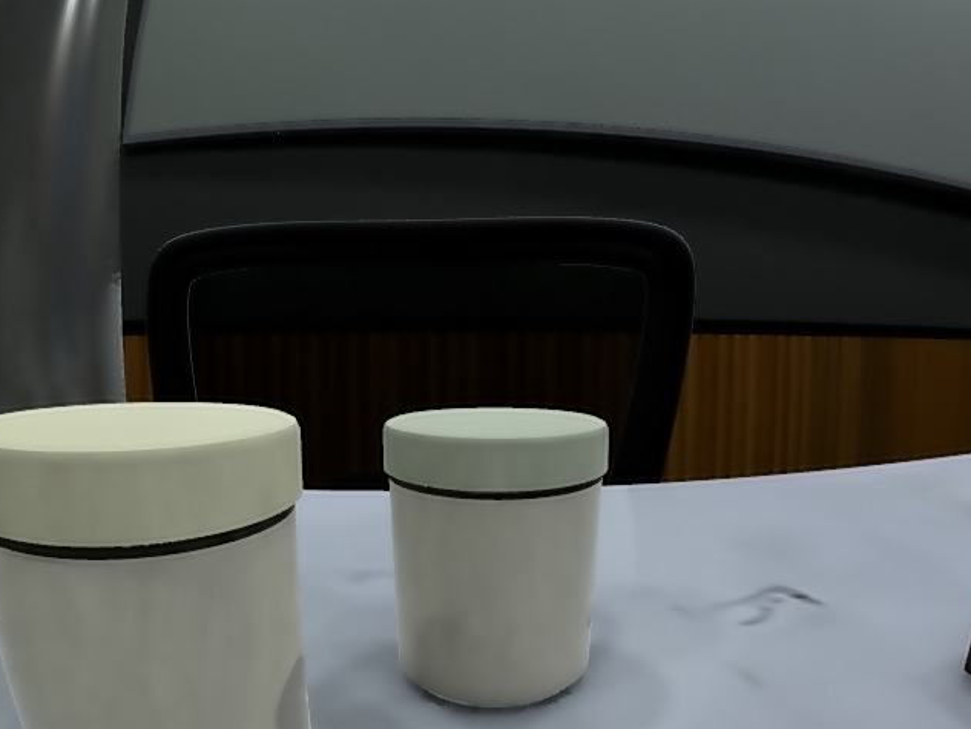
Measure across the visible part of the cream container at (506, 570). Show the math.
Physical size ~ 4.5 cm
Opposite edges: (393, 557), (596, 557)
Size in the image = 596 - 393 = 203 px
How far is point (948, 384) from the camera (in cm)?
131.0
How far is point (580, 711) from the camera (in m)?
0.124
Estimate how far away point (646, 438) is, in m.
0.466
